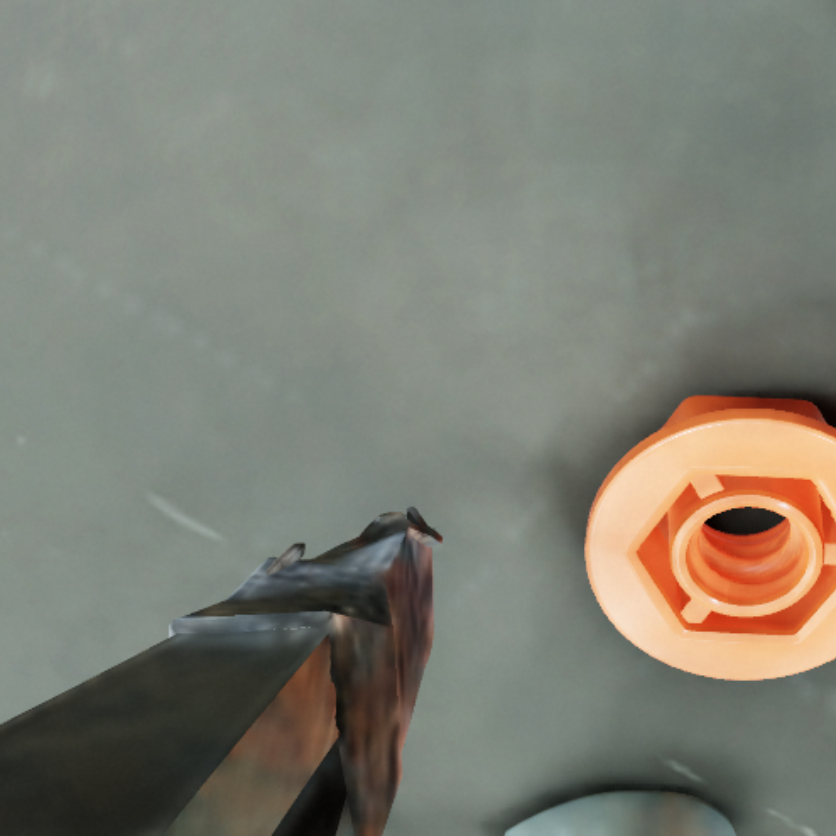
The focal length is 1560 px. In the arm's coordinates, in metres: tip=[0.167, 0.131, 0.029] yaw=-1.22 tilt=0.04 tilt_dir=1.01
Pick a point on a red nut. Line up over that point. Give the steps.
Red nut: pixel (745, 625)
Spot straight below the gripper: (711, 466)
Error right in the image ≈ 0.004 m
Error up in the image ≈ -0.022 m
Image right, in the arm's axes = (cos(yaw), sin(yaw)) = (cos(-1.22), sin(-1.22)) = (0.344, -0.939)
Image up, in the arm's axes = (-sin(yaw), cos(yaw)) = (0.939, 0.344)
Move = error right × image right + error up × image up = 0.004 × (0.344, -0.939) + (-0.022) × (0.939, 0.344) = (-0.019, -0.011) m
Goal = tip + move = (0.167, 0.131) + (-0.019, -0.011) = (0.148, 0.120) m
Length of the move = √((-0.019)² + (-0.011)²) = 0.022 m
Already lined up (within 0.02 m)? 0.022 ≥ 0.02, so no
